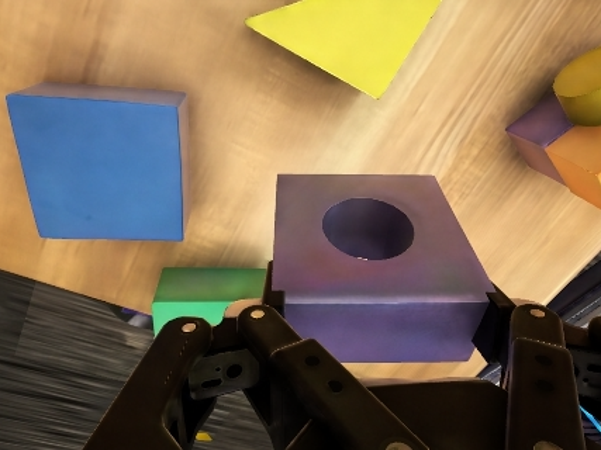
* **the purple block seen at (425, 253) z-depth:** 147 millimeters
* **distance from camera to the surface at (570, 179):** 221 millimeters
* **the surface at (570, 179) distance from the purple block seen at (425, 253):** 132 millimeters
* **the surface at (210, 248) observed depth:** 269 millimeters
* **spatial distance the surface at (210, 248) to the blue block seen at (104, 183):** 87 millimeters
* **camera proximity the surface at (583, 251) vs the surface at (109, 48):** the surface at (109, 48)
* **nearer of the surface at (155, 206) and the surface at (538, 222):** the surface at (155, 206)
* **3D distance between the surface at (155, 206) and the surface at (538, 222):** 264 millimeters
